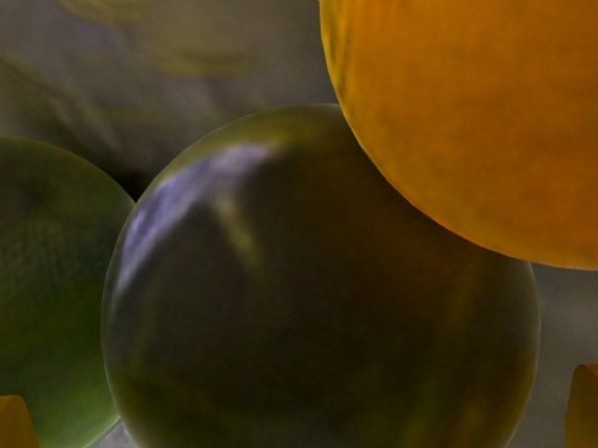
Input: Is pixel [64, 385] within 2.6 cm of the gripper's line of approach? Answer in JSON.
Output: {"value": false}
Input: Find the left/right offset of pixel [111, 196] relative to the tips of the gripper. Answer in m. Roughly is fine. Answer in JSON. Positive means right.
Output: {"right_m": -0.03}
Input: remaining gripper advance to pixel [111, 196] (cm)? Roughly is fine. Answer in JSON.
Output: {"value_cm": 4}
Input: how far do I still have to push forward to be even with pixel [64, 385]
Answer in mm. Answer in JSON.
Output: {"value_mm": 15}
